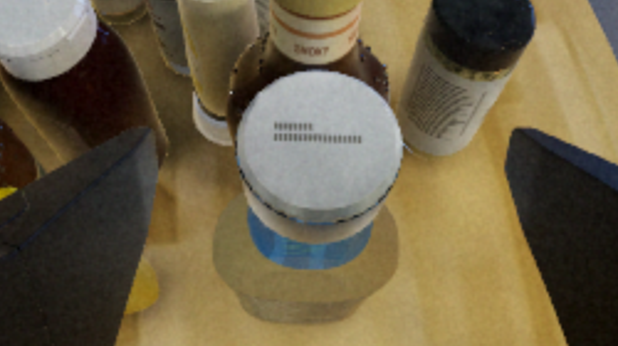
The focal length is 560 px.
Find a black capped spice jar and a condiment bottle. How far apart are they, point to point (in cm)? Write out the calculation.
Black capped spice jar: at (456, 107), depth: about 29.6 cm
Condiment bottle: at (320, 285), depth: about 19.8 cm
Offset in the image plane: about 10.7 cm
Depth offset = 29.6 - 19.8 = 9.8 cm
Total distance = sqrt(offset in the image plane^2 + depth offset^2) = sqrt(10.7^2 + 9.8^2) = 14.5 cm
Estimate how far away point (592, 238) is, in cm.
7.8
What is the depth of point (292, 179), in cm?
13.1
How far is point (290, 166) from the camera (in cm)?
13.3
